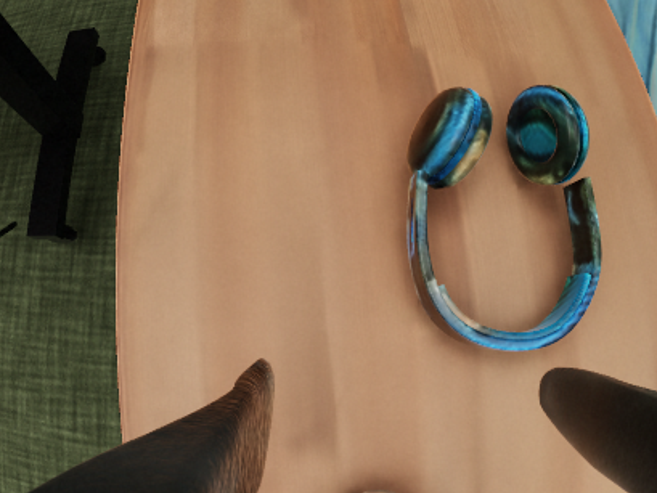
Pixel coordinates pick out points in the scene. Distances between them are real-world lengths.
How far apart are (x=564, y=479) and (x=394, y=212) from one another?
222 millimetres

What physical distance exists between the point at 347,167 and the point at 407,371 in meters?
0.137

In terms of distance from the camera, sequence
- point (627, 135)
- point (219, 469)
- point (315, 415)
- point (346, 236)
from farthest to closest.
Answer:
point (627, 135) → point (346, 236) → point (315, 415) → point (219, 469)

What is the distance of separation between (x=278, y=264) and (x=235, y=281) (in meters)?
0.030

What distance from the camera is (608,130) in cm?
31.5

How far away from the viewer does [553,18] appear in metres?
0.338

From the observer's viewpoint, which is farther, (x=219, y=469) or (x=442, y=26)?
(x=442, y=26)

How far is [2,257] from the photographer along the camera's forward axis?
28.95 inches

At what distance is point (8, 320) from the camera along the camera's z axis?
71.0 centimetres

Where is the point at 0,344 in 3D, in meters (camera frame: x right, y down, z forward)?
(-0.622, 0.197, 0.699)

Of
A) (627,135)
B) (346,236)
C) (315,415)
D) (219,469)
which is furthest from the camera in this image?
(627,135)

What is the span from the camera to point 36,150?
0.786 m

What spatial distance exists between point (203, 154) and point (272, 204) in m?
0.061

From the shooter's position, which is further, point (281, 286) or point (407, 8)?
point (407, 8)

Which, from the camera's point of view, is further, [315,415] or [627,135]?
[627,135]

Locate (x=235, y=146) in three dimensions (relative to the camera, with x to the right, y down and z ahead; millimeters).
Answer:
(-63, -68, 301)

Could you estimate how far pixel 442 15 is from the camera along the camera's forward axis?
33.2cm

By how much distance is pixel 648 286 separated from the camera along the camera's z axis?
288mm

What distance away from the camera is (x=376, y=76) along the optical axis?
1.037 feet

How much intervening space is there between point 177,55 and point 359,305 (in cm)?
23.2

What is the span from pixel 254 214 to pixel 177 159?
0.226 ft

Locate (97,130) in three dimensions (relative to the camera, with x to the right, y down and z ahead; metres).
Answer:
(-0.456, -0.228, 0.797)

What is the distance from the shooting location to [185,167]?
0.297 meters
